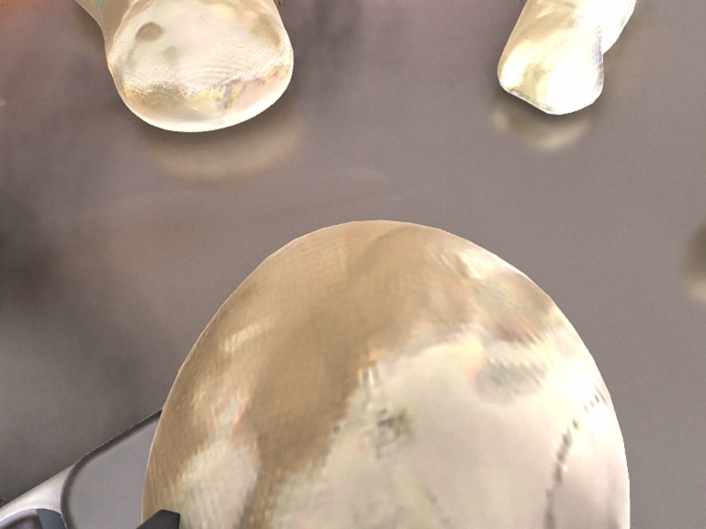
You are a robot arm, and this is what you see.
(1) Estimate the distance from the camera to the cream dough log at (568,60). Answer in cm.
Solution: 27.2 cm.
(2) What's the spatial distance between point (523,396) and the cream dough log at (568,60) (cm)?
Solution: 22.0 cm.
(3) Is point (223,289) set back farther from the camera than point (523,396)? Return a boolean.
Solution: True
